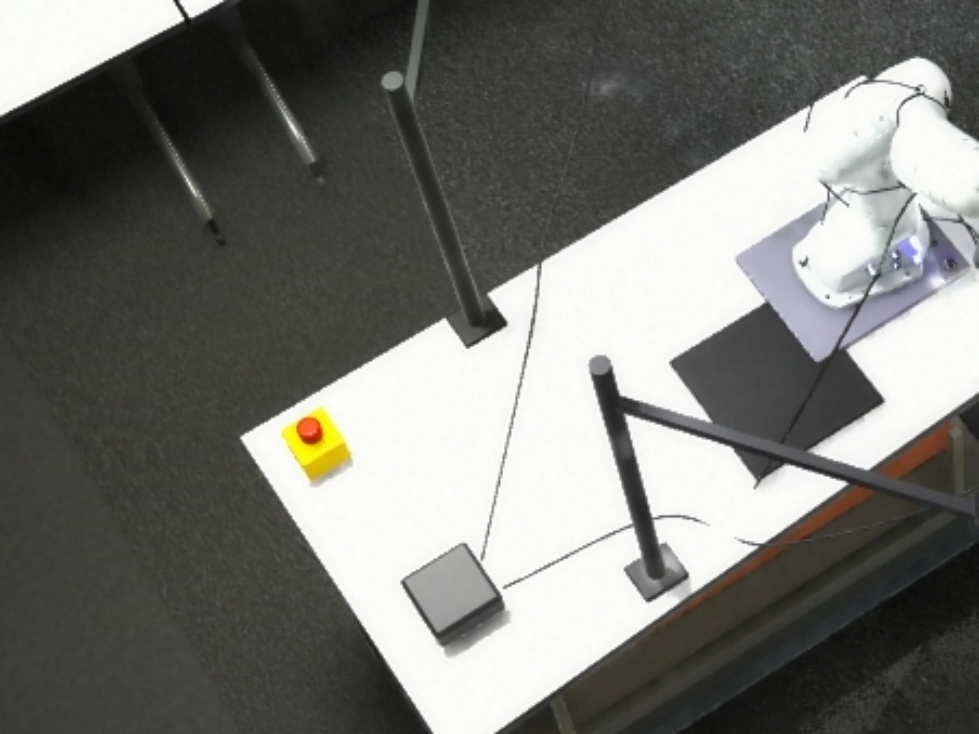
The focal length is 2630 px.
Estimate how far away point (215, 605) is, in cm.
493.5
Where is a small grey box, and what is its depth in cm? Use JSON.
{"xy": [453, 583], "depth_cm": 402.7}
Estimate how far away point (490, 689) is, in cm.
399.6
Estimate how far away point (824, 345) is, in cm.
420.0
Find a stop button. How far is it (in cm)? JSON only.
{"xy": [312, 451], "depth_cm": 414.4}
